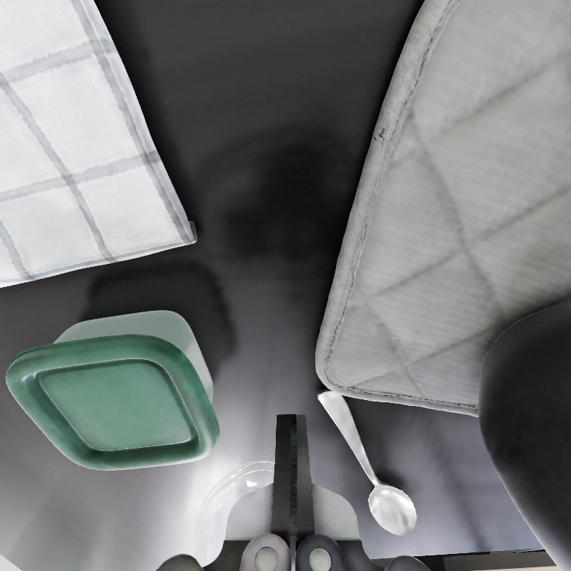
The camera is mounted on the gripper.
How far is pixel (85, 99) to pixel (374, 531)? Use millimeters. Tell me briefly.

About 382 mm, straight-line.

How far is the silver spoon at (384, 501) to pixel (397, 363)? Use millimeters. Tell me briefly.

About 160 mm, straight-line.

How far is pixel (472, 390) to pixel (433, 139)? Use millimeters. Tell me briefly.

About 147 mm, straight-line.

How far is pixel (260, 266) to pixel (192, 147)? Use millimeters. Tell me briefly.

About 62 mm, straight-line.

